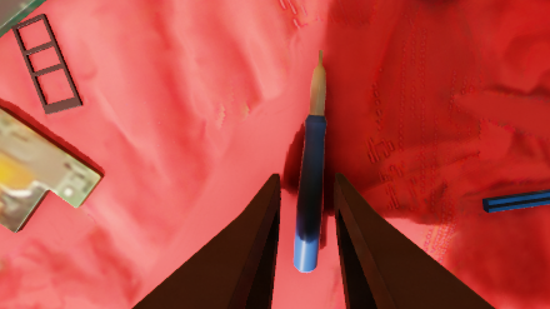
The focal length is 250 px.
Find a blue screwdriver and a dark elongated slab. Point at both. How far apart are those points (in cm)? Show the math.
Blue screwdriver: at (318, 91), depth ≈ 10.3 cm
Dark elongated slab: at (3, 9), depth ≈ 9.9 cm
Offset across the image ≈ 13.0 cm
Depth offset = 10.3 − 9.9 = 0.4 cm
Straight-line distance = √(offset across the image² + depth offset²) = √(13.0² + 0.4²) = 13.0 cm
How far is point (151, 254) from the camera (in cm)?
11.3
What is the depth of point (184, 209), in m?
0.112
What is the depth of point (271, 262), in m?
0.088
